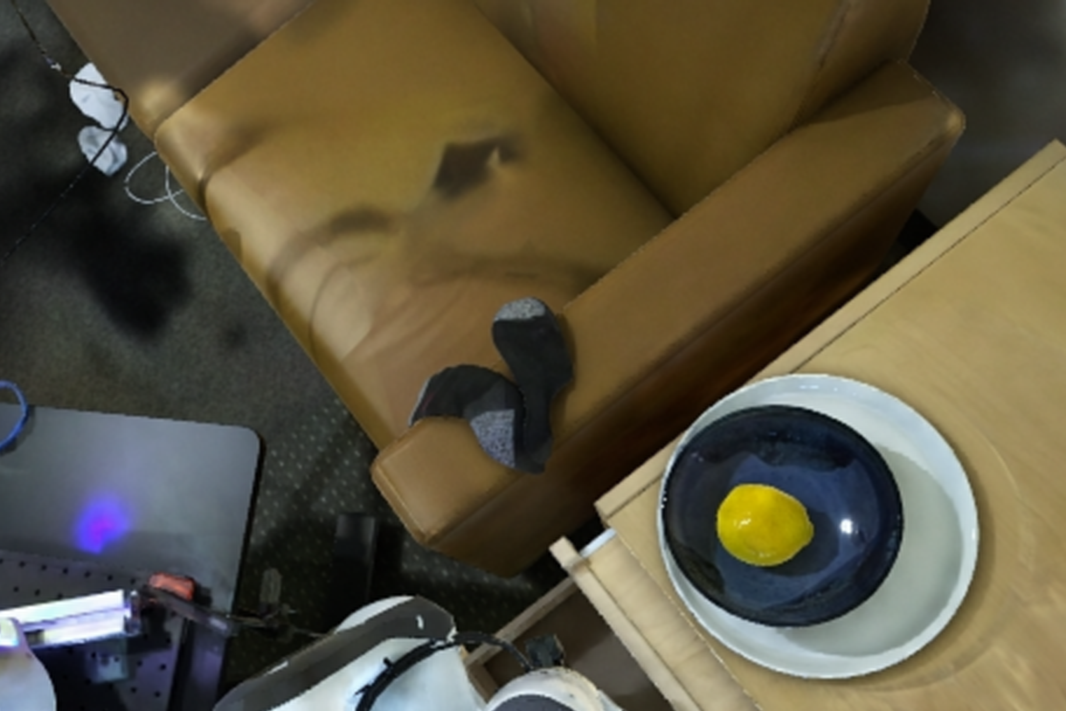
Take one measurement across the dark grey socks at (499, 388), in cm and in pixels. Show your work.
Actual span ≈ 15.4 cm
Edges: (479, 439), (535, 299)
Span in the image = √((535 − 479)² + (439 − 299)²) = 151 px
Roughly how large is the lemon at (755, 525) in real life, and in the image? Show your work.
Actual span ≈ 7.7 cm
Edges: (717, 525), (813, 525)
Span in the image = 813 − 717 = 96 px
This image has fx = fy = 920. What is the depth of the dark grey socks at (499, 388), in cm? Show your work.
Distance = focal length × actual span ÷ span in the image = 920 × 15.4 ÷ 151 = 93.8 cm
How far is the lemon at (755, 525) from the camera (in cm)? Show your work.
Distance = focal length × actual span ÷ span in the image = 920 × 7.7 ÷ 96 = 73.8 cm
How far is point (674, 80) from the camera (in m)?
1.049
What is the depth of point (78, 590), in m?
0.929
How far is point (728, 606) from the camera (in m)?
0.752
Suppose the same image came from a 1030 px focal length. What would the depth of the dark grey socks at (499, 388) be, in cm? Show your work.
Distance = focal length × actual span ÷ span in the image = 1030 × 15.4 ÷ 151 = 105.0 cm
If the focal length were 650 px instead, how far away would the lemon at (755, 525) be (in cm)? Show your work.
Distance = focal length × actual span ÷ span in the image = 650 × 7.7 ÷ 96 = 52.1 cm
